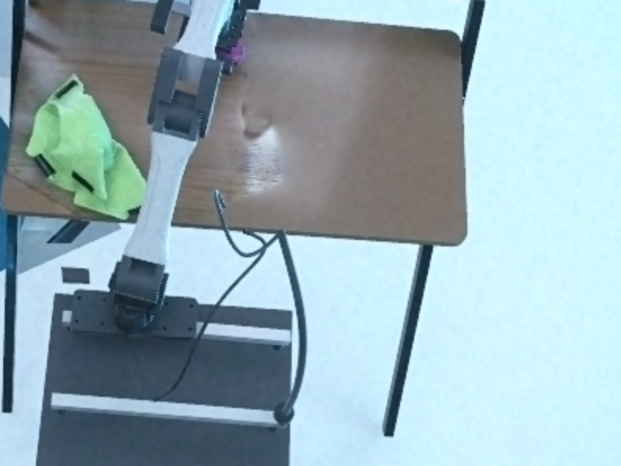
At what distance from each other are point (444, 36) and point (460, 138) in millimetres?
216

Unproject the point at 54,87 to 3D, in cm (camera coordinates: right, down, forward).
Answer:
(-44.8, -25.5, 215.9)

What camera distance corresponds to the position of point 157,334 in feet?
6.501

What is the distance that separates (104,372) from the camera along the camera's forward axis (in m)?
2.013

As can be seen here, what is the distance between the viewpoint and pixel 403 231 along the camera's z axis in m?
2.154

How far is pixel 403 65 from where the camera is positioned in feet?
7.524

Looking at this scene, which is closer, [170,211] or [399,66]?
[170,211]

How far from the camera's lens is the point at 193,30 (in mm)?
1851

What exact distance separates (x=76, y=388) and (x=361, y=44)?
2.683 feet

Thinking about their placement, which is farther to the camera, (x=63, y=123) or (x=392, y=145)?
(x=392, y=145)

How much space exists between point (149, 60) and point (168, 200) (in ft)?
1.461

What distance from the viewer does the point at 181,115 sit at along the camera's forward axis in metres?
1.829

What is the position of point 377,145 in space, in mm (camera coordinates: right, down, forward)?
(118, -156, 2215)

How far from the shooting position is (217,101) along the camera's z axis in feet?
7.217

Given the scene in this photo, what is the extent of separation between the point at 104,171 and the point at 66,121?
105 mm

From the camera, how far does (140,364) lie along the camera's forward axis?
6.655 feet

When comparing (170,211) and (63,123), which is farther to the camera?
(63,123)
